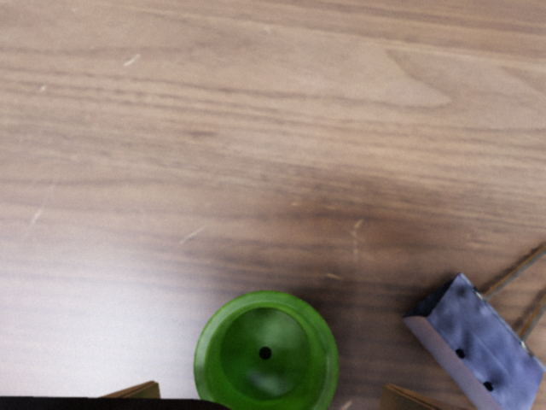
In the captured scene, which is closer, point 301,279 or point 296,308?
point 296,308

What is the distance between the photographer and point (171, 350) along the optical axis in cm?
19.0

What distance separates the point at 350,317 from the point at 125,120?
0.442 feet

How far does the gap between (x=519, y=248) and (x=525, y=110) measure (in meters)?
0.066

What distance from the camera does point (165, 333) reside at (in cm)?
19.1

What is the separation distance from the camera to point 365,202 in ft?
0.671

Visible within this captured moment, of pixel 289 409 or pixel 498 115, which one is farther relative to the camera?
pixel 498 115

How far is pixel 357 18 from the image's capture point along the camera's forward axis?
8.74 inches

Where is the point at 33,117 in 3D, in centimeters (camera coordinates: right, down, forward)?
(-11.0, -4.0, 20.7)

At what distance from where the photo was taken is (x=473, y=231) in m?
0.203

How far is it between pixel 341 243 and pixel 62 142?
0.134 metres

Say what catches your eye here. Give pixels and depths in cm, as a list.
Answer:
- binder clip (467, 326): 17.4 cm

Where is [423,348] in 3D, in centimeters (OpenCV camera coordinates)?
(6.4, 6.1, 19.3)

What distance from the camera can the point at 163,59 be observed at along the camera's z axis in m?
0.215

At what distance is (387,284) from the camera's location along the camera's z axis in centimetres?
19.8

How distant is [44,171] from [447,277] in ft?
0.609

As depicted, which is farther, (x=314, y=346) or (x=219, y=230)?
(x=219, y=230)

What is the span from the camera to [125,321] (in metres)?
0.191
